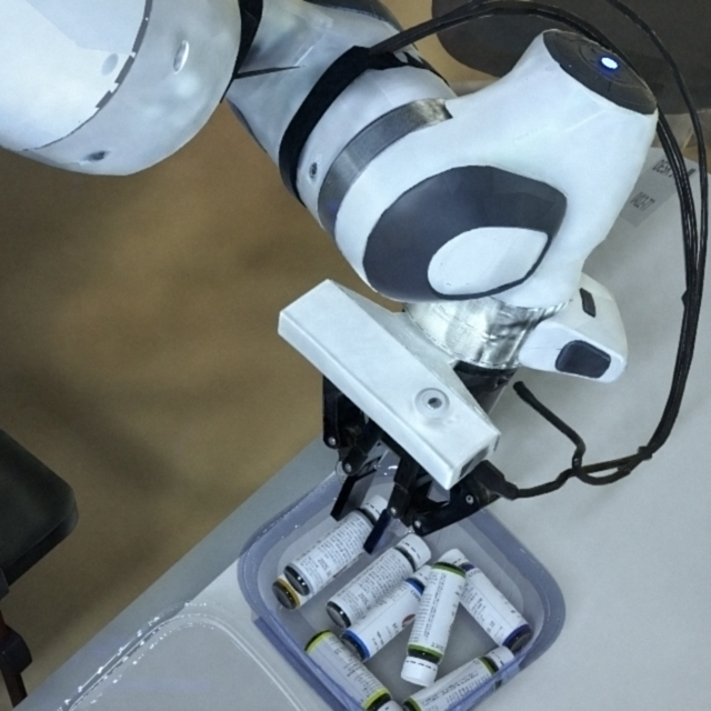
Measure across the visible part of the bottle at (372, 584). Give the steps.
True size ≈ 8.0 cm
Edges: (331, 618), (425, 542)
Apparent size = √((425 - 331)² + (618 - 542)²) = 121 px
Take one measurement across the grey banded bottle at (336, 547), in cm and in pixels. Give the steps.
True size ≈ 6.7 cm
Edges: (291, 585), (374, 516)
Apparent size = √((374 - 291)² + (585 - 516)²) = 108 px
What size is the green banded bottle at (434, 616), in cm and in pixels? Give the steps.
True size ≈ 6.4 cm
Edges: (422, 659), (450, 563)
Apparent size = √((450 - 422)² + (659 - 563)²) = 100 px
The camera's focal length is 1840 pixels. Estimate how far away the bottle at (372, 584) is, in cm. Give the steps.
Depth = focal length × true size / apparent size = 1840 × 8.0 / 121 = 121.7 cm
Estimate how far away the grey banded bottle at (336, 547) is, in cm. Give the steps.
Depth = focal length × true size / apparent size = 1840 × 6.7 / 108 = 114.1 cm
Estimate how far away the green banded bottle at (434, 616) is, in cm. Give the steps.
Depth = focal length × true size / apparent size = 1840 × 6.4 / 100 = 117.8 cm
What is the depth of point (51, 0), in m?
0.66
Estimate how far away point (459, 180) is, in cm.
88.2
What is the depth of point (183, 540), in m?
2.08
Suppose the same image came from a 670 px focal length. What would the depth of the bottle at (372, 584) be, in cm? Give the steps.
Depth = focal length × true size / apparent size = 670 × 8.0 / 121 = 44.3 cm
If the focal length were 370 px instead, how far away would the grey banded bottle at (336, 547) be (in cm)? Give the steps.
Depth = focal length × true size / apparent size = 370 × 6.7 / 108 = 23.0 cm
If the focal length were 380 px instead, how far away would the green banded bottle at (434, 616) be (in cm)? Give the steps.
Depth = focal length × true size / apparent size = 380 × 6.4 / 100 = 24.3 cm
